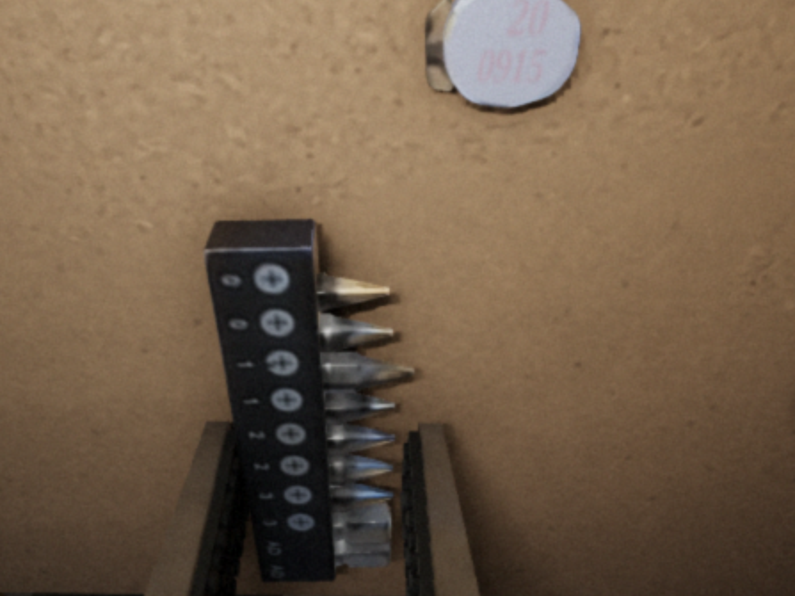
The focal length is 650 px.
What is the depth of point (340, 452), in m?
0.124
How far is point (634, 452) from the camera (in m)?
0.143
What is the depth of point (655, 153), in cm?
10.4
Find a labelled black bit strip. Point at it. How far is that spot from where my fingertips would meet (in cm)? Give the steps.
Where the fingertips would meet: pixel (325, 468), depth ≈ 13.1 cm
Labelled black bit strip: pixel (296, 365), depth ≈ 11.0 cm
Forward = object depth - fingertip depth = 11.0 - 13.1 = -2.1 cm
Right of the fingertips ≈ -0.4 cm
Down from the fingertips ≈ -2.3 cm
Straight-line distance = √(forward² + right² + down²) = √((-2.1)² + (-0.4)² + (-2.3)²) = 3.1 cm
